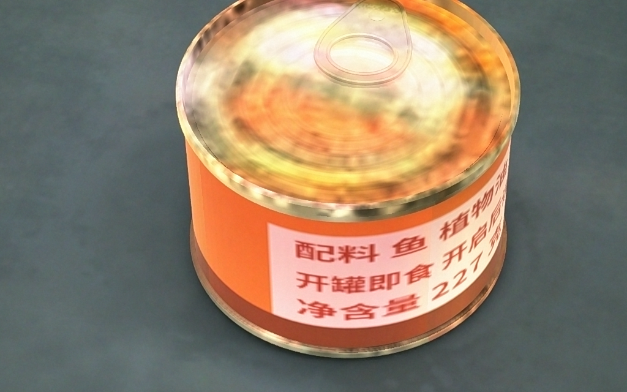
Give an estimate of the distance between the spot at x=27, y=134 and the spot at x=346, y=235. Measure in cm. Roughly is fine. 13 cm
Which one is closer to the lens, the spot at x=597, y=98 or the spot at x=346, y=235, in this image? the spot at x=346, y=235
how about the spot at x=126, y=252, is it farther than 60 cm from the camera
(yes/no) no
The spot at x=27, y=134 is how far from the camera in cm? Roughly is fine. 51 cm
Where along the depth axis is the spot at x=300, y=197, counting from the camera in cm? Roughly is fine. 42 cm
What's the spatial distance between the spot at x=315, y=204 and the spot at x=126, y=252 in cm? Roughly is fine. 8 cm
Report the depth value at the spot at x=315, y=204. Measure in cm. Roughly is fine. 41 cm
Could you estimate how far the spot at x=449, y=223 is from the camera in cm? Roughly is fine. 43 cm
